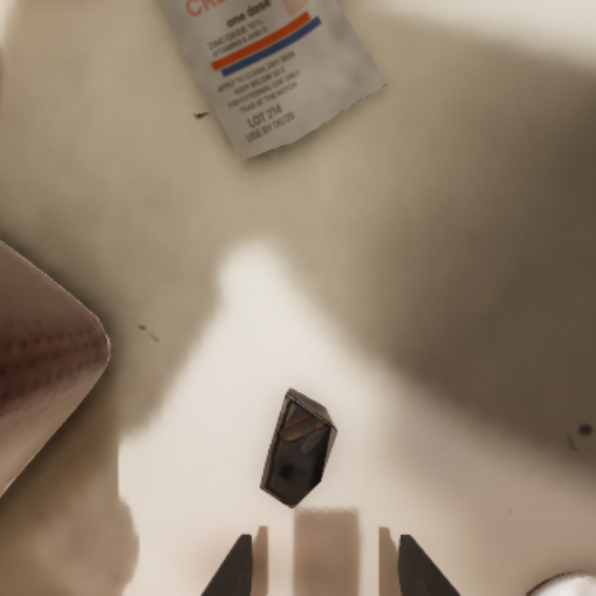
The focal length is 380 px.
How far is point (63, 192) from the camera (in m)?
0.161
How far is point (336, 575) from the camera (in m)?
0.157
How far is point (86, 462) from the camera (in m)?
0.165
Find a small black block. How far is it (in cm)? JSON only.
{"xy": [293, 480], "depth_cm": 14.6}
